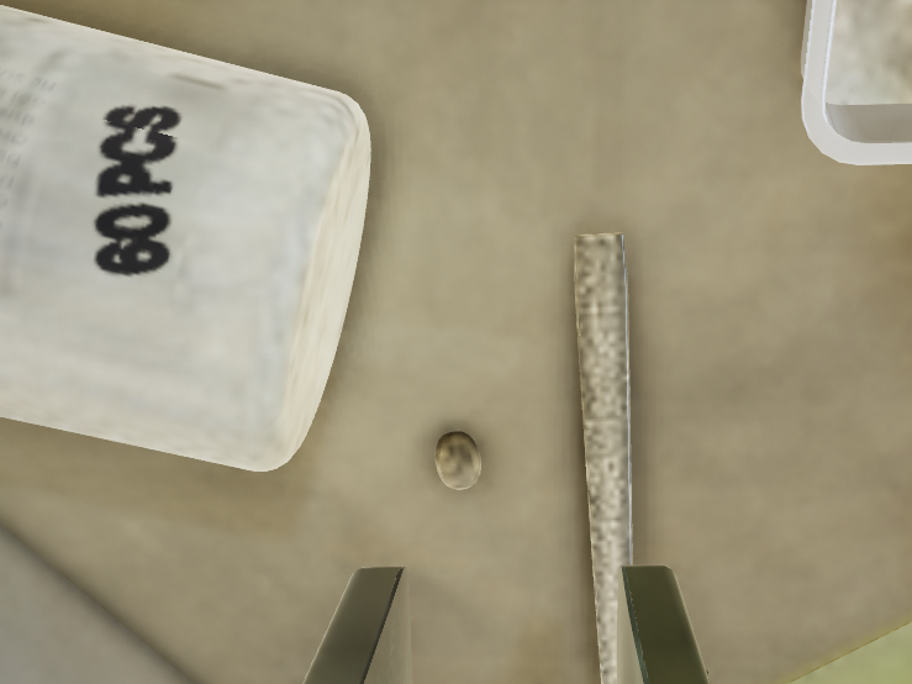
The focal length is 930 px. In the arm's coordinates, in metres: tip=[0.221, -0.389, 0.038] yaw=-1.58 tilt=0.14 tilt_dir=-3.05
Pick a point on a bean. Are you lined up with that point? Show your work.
Bean: at (463, 453)
Spot straight below the gripper: (522, 459)
Error right in the image ≈ -0.010 m
Error up in the image ≈ 0.003 m
Image right, in the arm's axes = (cos(yaw), sin(yaw)) = (cos(-1.58), sin(-1.58)) = (-0.009, -1.000)
Image up, in the arm's axes = (-sin(yaw), cos(yaw)) = (1.000, -0.009)
Move = error right * image right + error up * image up = -0.010 * (-0.009, -1.000) + 0.003 * (1.000, -0.009) = (0.003, 0.010) m
Target = tip + move = (0.221, -0.389) + (0.003, 0.010) = (0.224, -0.379) m
Length of the move = sqrt(0.003^2 + 0.010^2) = 0.010 m
Lined up (within 0.02 m)? 0.010 < 0.02, so yes
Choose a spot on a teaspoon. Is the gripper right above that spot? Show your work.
Teaspoon: at (609, 501)
Spot straight below the gripper: (522, 459)
Error right in the image ≈ 0.015 m
Error up in the image ≈ -0.005 m
Image right, in the arm's axes = (cos(yaw), sin(yaw)) = (cos(-1.58), sin(-1.58)) = (-0.009, -1.000)
Image up, in the arm's axes = (-sin(yaw), cos(yaw)) = (1.000, -0.009)
Move = error right * image right + error up * image up = 0.015 * (-0.009, -1.000) + (-0.005) * (1.000, -0.009) = (-0.005, -0.015) m
Target = tip + move = (0.221, -0.389) + (-0.005, -0.015) = (0.216, -0.404) m
Length of the move = sqrt((-0.005)^2 + (-0.015)^2) = 0.016 m
Lined up (within 0.02 m)? 0.016 < 0.02, so yes
